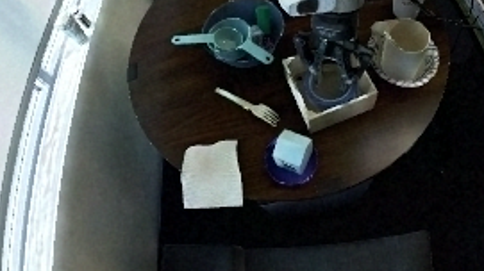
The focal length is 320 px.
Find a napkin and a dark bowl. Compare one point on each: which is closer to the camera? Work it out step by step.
Napkin: pixel (199, 177), depth ≈ 59.1 cm
Dark bowl: pixel (247, 13), depth ≈ 71.1 cm
Depths: 59.1 < 71.1
Closer to the camera: napkin
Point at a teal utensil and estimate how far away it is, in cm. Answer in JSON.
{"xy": [254, 49], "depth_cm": 60.7}
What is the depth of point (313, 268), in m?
1.057
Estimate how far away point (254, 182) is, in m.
0.564
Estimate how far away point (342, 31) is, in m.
0.447
